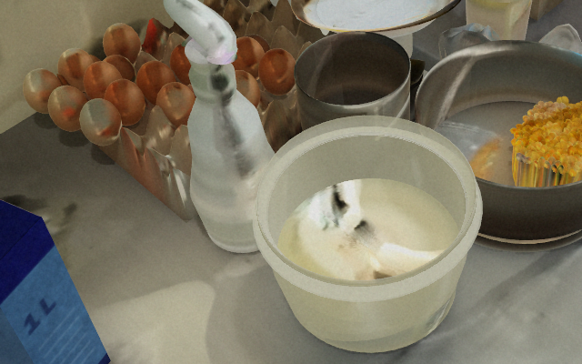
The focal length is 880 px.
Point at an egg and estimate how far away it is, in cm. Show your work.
Pixel: (66, 101)
Opposite edges: (60, 129), (71, 86)
Apparent size = √((71 - 60)² + (129 - 86)²) = 44 px
Physical size ≈ 4.7 cm
Depth = focal length · physical size / apparent size = 880 · 4.7 / 44 = 94.0 cm
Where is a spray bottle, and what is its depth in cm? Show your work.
Pixel: (224, 135)
Opposite edges: (188, 129), (259, 119)
Apparent size = √((259 - 188)² + (129 - 119)²) = 72 px
Physical size ≈ 6.2 cm
Depth = focal length · physical size / apparent size = 880 · 6.2 / 72 = 75.8 cm
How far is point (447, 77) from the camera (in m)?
0.865
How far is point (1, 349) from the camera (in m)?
0.704
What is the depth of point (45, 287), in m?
0.667
